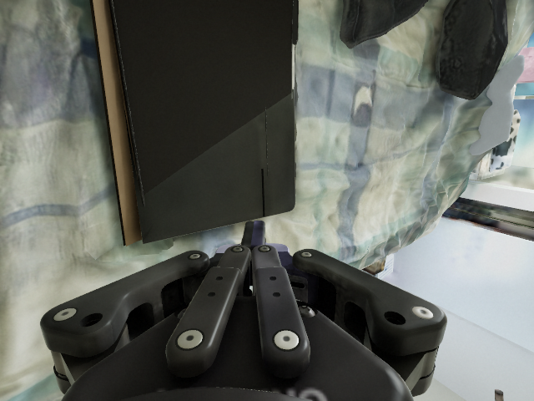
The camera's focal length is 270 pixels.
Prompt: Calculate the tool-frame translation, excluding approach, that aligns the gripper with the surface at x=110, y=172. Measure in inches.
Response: 6.2 left / 0.6 up

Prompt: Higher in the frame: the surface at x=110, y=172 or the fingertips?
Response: the surface at x=110, y=172

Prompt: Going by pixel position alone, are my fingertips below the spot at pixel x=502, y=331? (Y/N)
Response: N

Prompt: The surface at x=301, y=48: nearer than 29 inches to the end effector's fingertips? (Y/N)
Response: Y

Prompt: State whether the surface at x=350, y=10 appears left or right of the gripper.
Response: right

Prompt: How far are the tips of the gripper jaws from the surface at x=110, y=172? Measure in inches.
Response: 8.0

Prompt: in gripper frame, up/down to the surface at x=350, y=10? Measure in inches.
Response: 8.6 up

